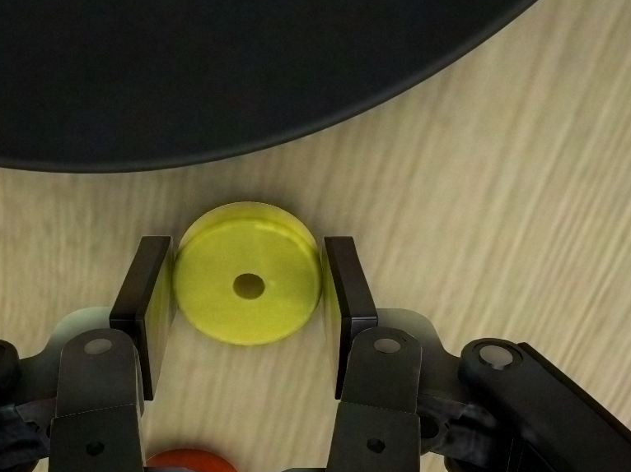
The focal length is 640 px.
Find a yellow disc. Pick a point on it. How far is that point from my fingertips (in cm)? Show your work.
Where the fingertips would meet: pixel (248, 262), depth: about 16.1 cm
Yellow disc: pixel (286, 302), depth: about 15.4 cm
Ahead = object depth - fingertip depth = 15.4 - 16.1 = -0.7 cm
Right of the fingertips: about 0.9 cm
Down from the fingertips: about 0.9 cm
Straight-line distance = sqrt(ahead^2 + right^2 + down^2) = sqrt((-0.7)^2 + 0.9^2 + 0.9^2) = 1.5 cm
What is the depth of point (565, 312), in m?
0.183
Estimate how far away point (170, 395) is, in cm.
19.5
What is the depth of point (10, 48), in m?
0.113
